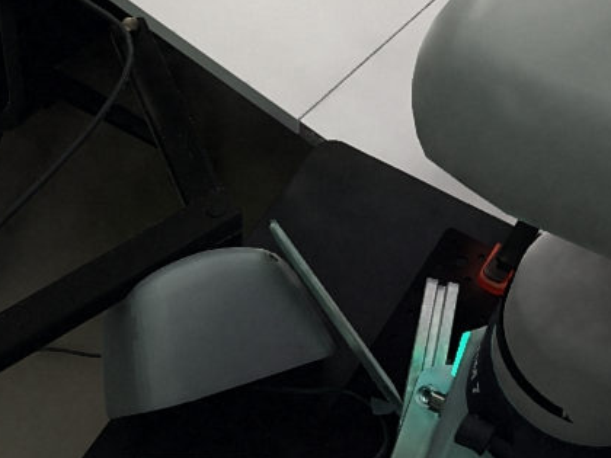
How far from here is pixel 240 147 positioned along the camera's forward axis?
2.030 m

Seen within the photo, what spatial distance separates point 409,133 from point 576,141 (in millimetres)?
735

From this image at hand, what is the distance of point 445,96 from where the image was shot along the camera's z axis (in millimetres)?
426

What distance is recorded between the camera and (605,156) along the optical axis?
1.314ft

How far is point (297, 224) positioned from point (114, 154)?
120.4 cm

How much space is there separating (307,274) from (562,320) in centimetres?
24.8

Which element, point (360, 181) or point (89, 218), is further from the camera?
point (89, 218)

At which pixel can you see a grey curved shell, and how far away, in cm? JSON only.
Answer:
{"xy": [189, 316], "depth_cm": 69.8}

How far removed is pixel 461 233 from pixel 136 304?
0.961 ft

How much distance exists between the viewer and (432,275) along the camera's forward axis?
0.835m

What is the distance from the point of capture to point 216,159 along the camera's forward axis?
2.014 meters

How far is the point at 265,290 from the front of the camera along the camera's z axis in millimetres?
722

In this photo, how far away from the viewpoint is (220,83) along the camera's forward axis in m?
2.113

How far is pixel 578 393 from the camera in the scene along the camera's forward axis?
0.526 meters

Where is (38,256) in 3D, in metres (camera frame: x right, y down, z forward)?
(-0.479, 0.050, 1.890)

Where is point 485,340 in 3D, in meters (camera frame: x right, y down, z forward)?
(0.105, 0.066, 0.610)

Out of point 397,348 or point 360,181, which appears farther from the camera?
point 360,181

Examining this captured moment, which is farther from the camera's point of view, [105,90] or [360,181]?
[105,90]
